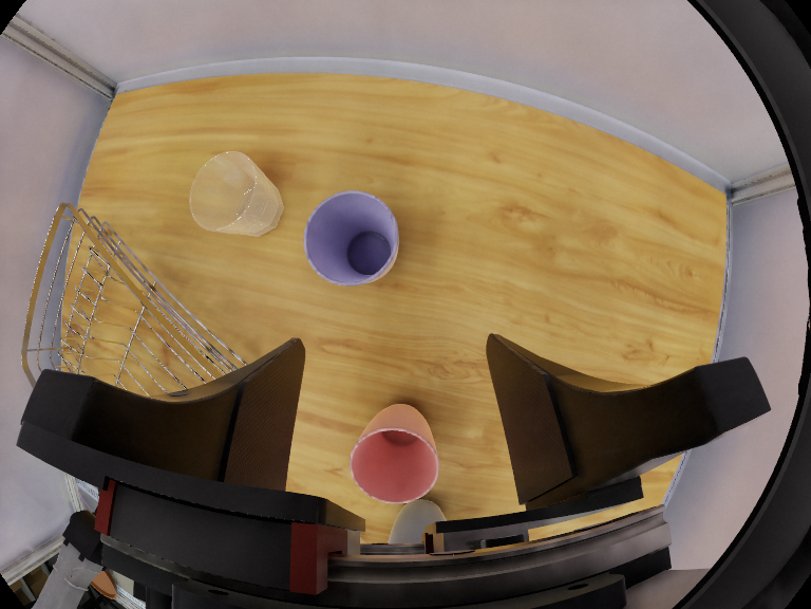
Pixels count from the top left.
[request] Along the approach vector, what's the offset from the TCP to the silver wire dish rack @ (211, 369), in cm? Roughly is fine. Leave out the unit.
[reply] 5
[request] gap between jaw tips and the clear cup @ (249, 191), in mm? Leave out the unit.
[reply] 324
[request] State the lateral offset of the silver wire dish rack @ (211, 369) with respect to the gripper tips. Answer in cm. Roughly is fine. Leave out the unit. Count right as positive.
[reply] -17
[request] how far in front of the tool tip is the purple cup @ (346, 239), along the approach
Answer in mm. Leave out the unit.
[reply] 199
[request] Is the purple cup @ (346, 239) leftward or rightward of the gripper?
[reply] left
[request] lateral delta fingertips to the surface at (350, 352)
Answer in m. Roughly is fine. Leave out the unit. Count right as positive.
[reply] -0.05
